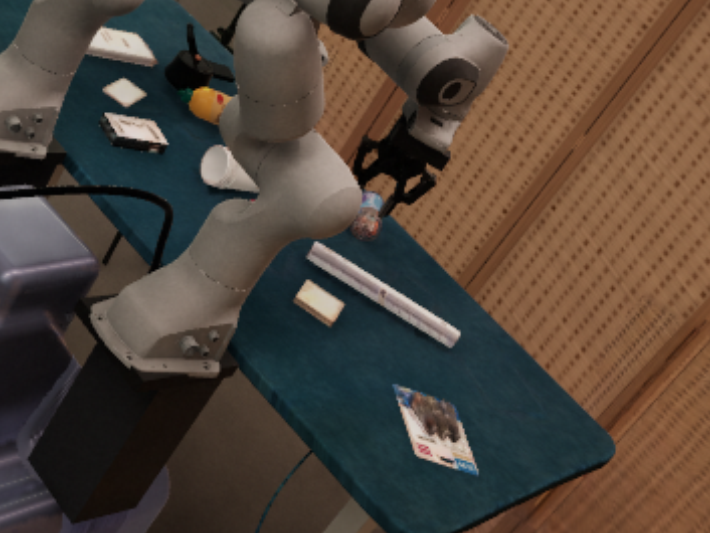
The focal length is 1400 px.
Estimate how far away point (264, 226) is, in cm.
190.9
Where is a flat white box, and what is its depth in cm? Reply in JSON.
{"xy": [117, 43], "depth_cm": 274.4}
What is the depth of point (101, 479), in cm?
215.7
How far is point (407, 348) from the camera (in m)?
2.44
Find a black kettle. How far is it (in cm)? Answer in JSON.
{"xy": [192, 79], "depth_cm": 272.5}
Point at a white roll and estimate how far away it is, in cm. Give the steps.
Pixel: (413, 314)
Endpoints: (311, 249), (456, 340)
Size in pixels = sqrt((456 - 311)^2 + (340 - 249)^2) = 171 px
Physical size ≈ 30.6 cm
Depth = focal length * physical size / size in pixels = 1400 * 30.6 / 171 = 250.5 cm
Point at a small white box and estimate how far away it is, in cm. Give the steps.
Pixel: (127, 129)
Endpoints: (100, 127), (164, 139)
Size in pixels = sqrt((164 - 100)^2 + (139 - 127)^2) = 65 px
Physical size ≈ 12.0 cm
Depth = focal length * physical size / size in pixels = 1400 * 12.0 / 65 = 258.5 cm
